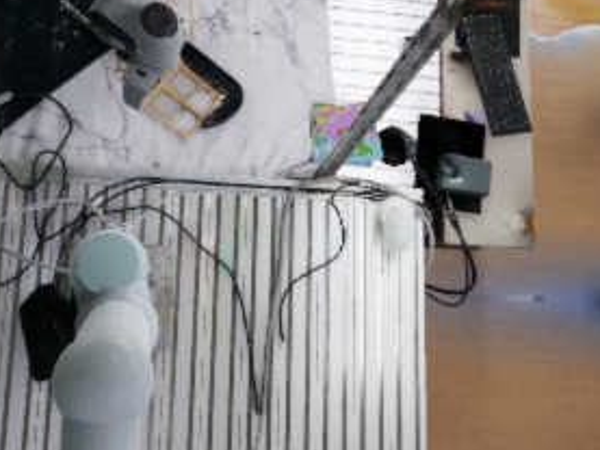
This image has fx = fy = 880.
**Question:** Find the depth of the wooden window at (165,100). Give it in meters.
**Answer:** roughly 1.99 meters

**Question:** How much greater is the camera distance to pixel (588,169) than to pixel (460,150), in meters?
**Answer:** roughly 0.91 meters

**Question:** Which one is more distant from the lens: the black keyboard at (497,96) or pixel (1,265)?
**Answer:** the black keyboard at (497,96)

